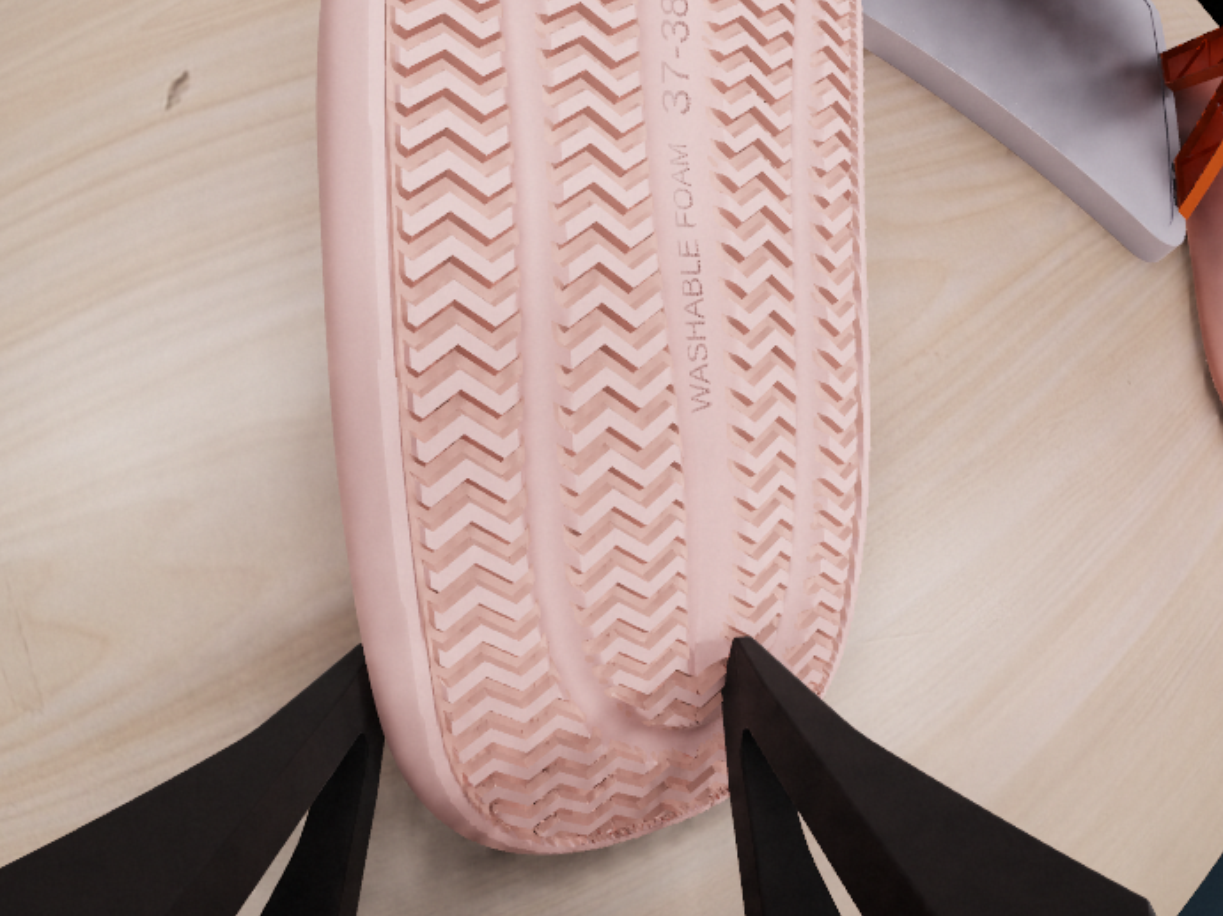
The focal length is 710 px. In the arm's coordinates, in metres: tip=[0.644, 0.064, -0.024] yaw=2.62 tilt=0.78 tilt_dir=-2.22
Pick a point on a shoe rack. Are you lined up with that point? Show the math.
Shoe rack: at (1064, 93)
Going straight down, the gripper lands at: (546, 668)
Offset right in the picture ≈ 0.204 m
Offset up in the picture ≈ 0.198 m
Picture right, in the arm's axes = (cos(yaw), sin(yaw)) = (cos(2.62), sin(2.62)) = (-0.867, 0.498)
Picture up, in the arm's axes = (-sin(yaw), cos(yaw)) = (-0.498, -0.867)
Move = offset right · picture right + offset up · picture up = 0.204 · (-0.867, 0.498) + 0.198 · (-0.498, -0.867) = (-0.275, -0.070) m
New position = tip + move = (0.644, 0.064) + (-0.275, -0.070) = (0.369, -0.006) m
Distance to move = √((-0.275)² + (-0.070)²) = 0.284 m
Lined up (within 0.02 m)? 0.284 ≥ 0.02, so no
